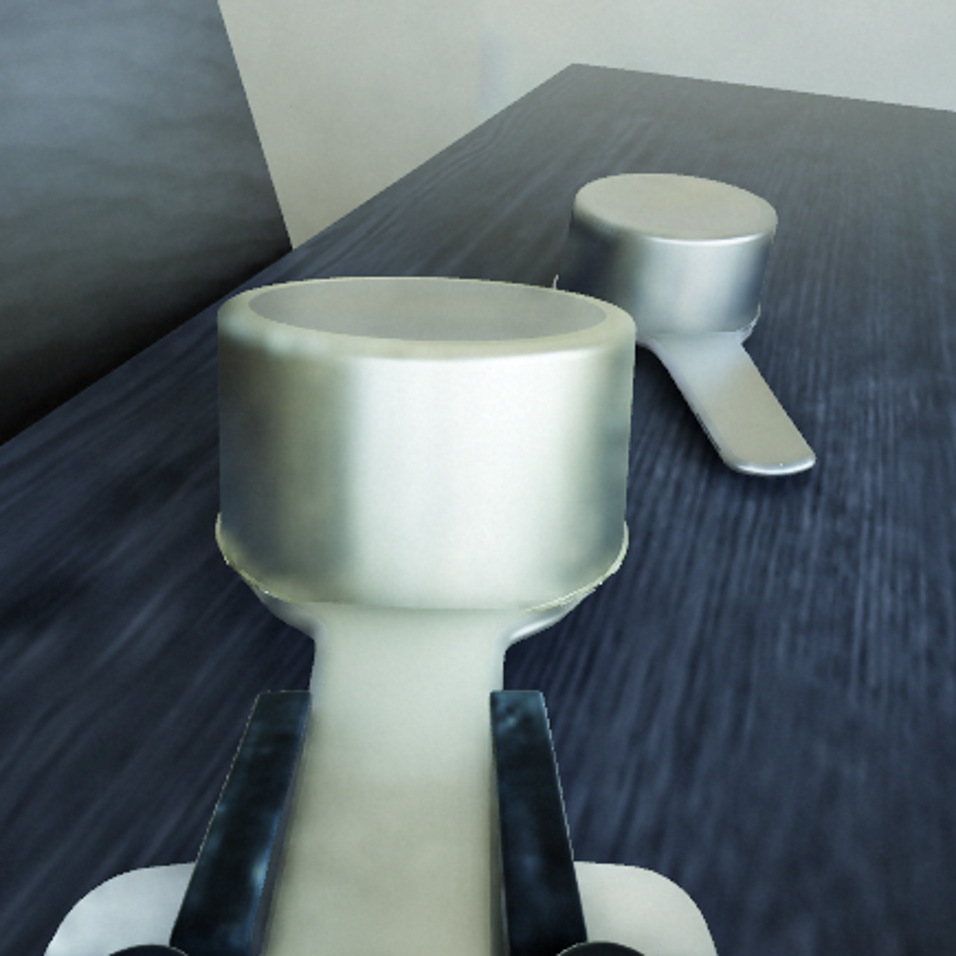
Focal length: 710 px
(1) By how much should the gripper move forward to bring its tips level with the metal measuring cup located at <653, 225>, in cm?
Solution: 15.9
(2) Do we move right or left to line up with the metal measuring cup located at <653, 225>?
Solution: right
